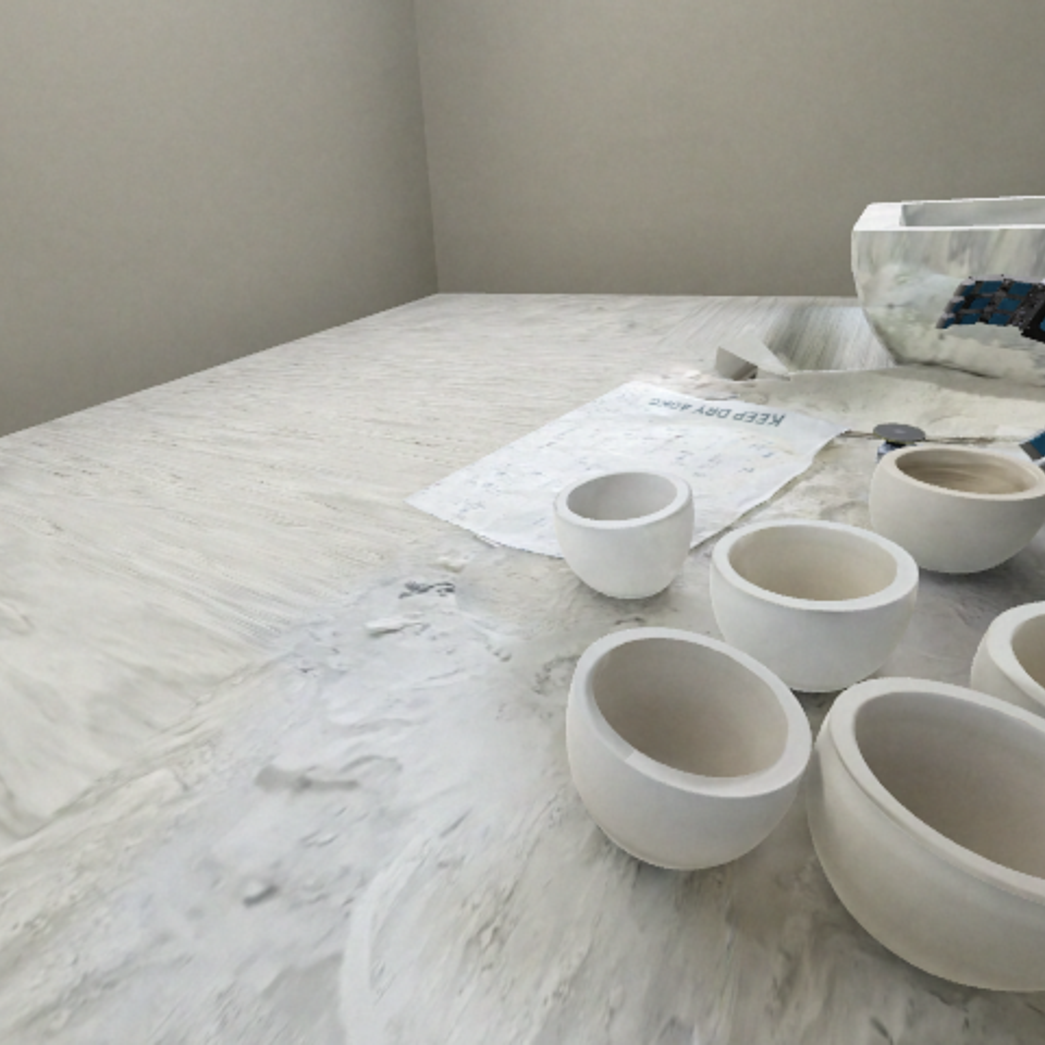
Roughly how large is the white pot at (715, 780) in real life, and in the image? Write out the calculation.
True size ≈ 24.1 cm
Edges: (644, 859), (717, 640)
Size in pixels = √((717 − 644)² + (859 − 640)²) = 231 px
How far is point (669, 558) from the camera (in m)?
0.907
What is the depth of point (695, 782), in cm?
50.2
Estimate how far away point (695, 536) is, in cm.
112.6
